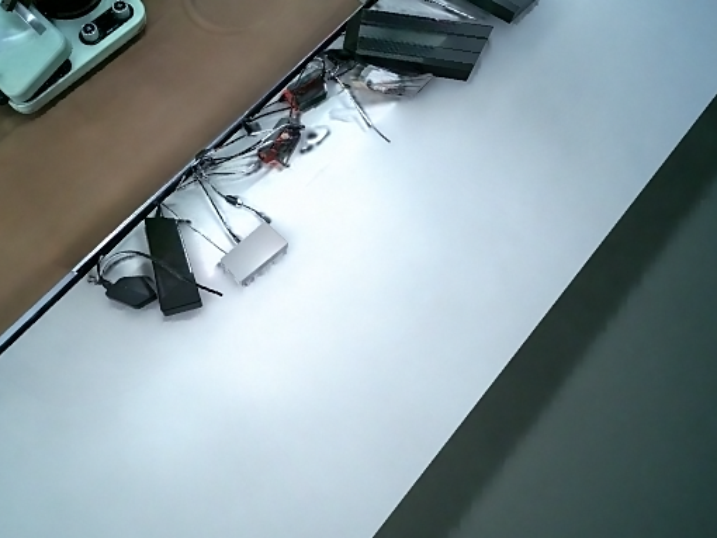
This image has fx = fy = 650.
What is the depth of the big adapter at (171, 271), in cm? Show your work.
True span ≈ 19.5 cm
Edge pixels: (158, 217), (182, 311)
Apparent span = √((182 − 158)² + (311 − 217)²) = 97 px
Distance from the camera = focal length × true span ÷ apparent span = 650 × 19.5 ÷ 97 = 130.7 cm
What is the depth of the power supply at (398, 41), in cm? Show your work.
True span ≈ 30.6 cm
Edge pixels: (344, 34), (480, 53)
Apparent span = √((480 − 344)² + (53 − 34)²) = 137 px
Distance from the camera = focal length × true span ÷ apparent span = 650 × 30.6 ÷ 137 = 145.2 cm
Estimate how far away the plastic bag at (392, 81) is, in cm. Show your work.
True span ≈ 14.6 cm
Edge pixels: (359, 77), (424, 85)
Apparent span = √((424 − 359)² + (85 − 77)²) = 65 px
Distance from the camera = focal length × true span ÷ apparent span = 650 × 14.6 ÷ 65 = 146.0 cm
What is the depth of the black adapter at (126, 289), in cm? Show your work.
True span ≈ 7.0 cm
Edge pixels: (119, 279), (141, 307)
Apparent span = √((141 − 119)² + (307 − 279)²) = 36 px
Distance from the camera = focal length × true span ÷ apparent span = 650 × 7.0 ÷ 36 = 126.4 cm
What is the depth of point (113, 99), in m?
1.399
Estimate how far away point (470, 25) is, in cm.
147.5
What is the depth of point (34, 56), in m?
1.289
